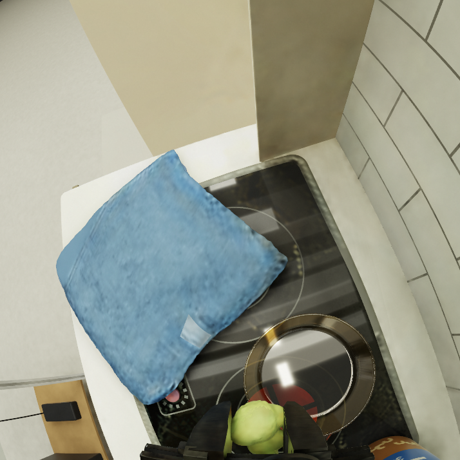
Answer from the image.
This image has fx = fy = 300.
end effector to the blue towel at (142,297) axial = 5.9 centimeters
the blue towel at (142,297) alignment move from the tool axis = 8.6 centimeters left and 5.9 centimeters up
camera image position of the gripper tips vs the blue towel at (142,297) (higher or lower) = lower
